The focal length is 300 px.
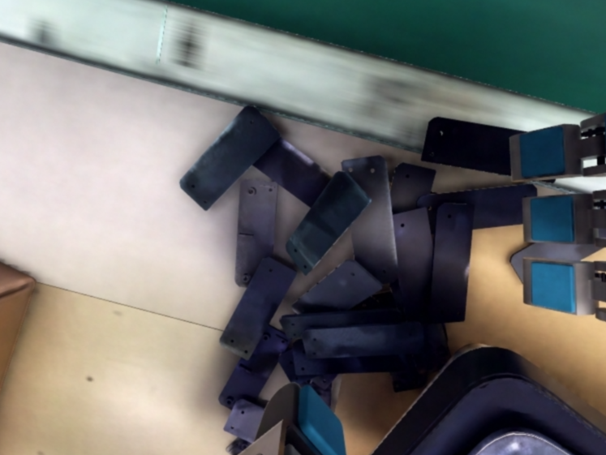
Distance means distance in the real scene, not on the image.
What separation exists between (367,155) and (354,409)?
20.6 cm

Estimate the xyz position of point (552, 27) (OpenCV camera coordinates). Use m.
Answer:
(0.169, -0.136, 0.171)

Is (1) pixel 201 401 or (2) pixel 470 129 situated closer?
(2) pixel 470 129

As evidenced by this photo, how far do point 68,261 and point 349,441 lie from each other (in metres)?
0.27

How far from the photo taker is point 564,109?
0.515 ft

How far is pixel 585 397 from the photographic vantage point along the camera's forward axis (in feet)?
0.69

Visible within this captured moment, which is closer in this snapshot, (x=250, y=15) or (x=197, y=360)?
(x=250, y=15)

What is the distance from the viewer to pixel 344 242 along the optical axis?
22.4 cm

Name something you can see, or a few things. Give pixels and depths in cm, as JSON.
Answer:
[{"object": "dark cover plate", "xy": [484, 149], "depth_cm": 16.8}, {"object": "grey cover plate", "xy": [350, 289], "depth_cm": 19.4}]

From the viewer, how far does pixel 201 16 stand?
19.0cm

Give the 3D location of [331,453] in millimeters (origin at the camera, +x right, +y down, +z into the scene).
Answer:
(10, 67, 93)

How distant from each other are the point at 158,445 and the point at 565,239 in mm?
353

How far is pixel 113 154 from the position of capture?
0.24m

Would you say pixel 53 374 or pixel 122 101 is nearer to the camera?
pixel 122 101

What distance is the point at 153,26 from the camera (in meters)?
0.20

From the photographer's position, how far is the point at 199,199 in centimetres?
23.1

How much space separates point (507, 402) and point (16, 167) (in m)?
0.36

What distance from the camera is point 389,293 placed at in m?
0.22
